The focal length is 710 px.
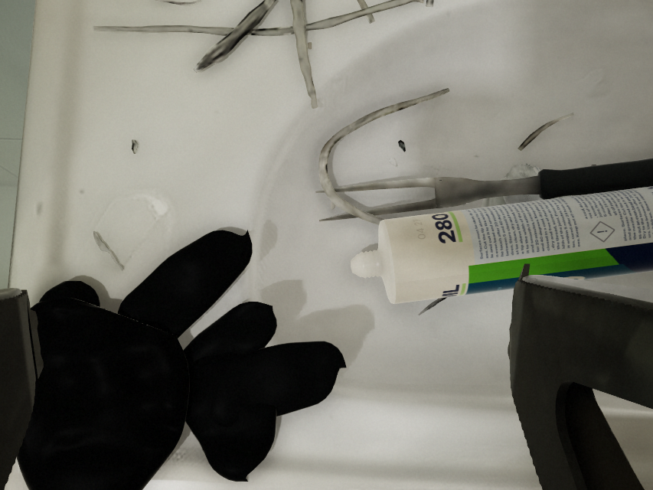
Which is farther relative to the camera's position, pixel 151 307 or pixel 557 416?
pixel 151 307

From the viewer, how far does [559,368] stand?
79 millimetres

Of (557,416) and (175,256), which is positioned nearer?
(557,416)

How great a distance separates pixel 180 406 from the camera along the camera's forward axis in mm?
318

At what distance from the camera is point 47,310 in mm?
321

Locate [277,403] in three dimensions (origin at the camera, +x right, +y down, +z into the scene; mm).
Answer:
(-23, 74, 331)

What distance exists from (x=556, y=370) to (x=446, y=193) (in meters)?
0.344

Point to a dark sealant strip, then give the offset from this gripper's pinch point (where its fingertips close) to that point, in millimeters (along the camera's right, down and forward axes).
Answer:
[242, 27], offset (-36, -121, 260)

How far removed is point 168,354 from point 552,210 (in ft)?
0.712

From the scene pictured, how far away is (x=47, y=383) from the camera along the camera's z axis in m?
0.316

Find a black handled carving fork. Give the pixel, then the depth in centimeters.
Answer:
[573, 178], 41.1 centimeters

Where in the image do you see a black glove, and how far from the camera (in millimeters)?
(125, 409), 316 millimeters

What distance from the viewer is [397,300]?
1.288ft

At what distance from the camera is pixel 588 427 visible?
0.273 feet

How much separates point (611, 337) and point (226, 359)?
0.919ft

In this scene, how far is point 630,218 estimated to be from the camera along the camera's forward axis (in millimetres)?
384

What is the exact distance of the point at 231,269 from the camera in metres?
0.337

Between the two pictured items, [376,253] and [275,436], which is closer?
[275,436]

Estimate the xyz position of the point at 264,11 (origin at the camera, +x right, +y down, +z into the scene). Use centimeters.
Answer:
(-3.2, -11.8, 36.0)

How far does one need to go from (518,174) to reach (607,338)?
404 mm
